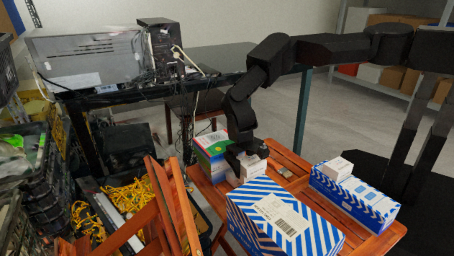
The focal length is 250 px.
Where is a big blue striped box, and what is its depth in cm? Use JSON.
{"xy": [314, 237], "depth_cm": 49.0}
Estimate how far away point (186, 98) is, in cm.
105.5
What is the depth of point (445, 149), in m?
1.915
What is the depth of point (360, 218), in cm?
67.0
